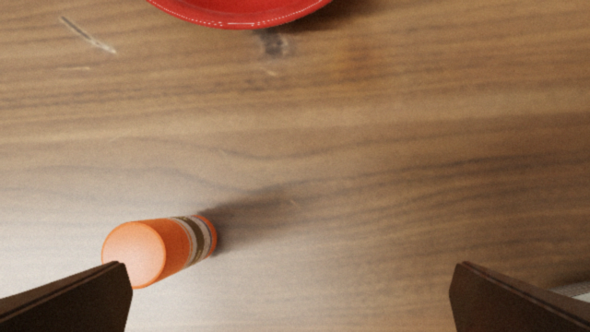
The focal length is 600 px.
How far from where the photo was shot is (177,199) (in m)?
0.337

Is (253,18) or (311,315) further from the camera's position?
(311,315)

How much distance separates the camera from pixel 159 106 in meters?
0.341

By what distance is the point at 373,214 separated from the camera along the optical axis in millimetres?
331

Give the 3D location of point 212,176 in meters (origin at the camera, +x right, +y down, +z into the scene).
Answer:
(-0.046, 0.006, 0.337)

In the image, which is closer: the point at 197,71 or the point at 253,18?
the point at 253,18

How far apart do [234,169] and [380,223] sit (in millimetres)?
86

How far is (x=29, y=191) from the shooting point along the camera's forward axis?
0.342m

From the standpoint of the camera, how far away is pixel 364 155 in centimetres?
33.3

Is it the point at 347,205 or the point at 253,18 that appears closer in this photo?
the point at 253,18

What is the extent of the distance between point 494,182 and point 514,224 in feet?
0.082

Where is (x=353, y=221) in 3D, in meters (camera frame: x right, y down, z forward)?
(0.032, 0.031, 0.331)

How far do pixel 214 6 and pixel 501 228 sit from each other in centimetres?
19.3

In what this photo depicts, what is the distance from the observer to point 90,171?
0.341 m

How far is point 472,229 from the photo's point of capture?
1.075 ft

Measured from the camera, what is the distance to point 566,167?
0.327 metres

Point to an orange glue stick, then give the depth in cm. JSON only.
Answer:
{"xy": [203, 234], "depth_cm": 29.9}

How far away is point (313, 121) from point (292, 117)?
1.2cm
